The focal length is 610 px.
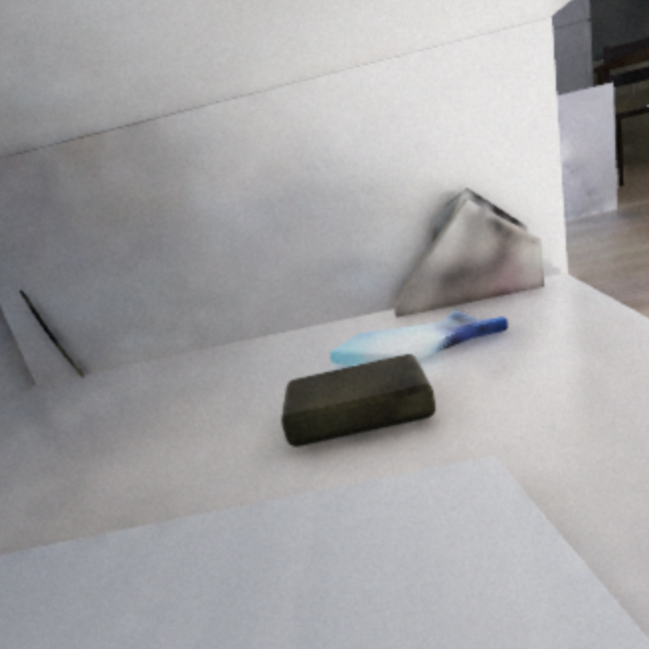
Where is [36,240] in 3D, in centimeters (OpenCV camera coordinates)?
(-22.2, -5.6, 50.8)

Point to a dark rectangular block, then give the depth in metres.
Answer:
(329, 398), 0.278 metres

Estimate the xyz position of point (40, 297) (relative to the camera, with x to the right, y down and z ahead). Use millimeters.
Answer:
(-228, -13, 518)

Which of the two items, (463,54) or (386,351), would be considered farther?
(463,54)

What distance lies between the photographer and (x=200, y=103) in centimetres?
46.9

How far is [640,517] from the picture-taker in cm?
16.5

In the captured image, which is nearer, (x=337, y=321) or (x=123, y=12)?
(x=123, y=12)

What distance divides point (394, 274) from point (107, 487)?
0.953 feet

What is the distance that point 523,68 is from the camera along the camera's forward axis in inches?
18.12

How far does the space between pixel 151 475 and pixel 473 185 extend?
12.74 inches

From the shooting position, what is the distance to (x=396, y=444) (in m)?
0.252

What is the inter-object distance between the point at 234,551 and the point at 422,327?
10.09 inches

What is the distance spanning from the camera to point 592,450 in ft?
0.686

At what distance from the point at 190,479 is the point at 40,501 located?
0.077m

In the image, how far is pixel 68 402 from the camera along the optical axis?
1.475 ft

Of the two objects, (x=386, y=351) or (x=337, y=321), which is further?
(x=337, y=321)

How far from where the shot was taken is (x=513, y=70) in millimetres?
461

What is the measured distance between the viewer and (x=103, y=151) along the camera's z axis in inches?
19.32
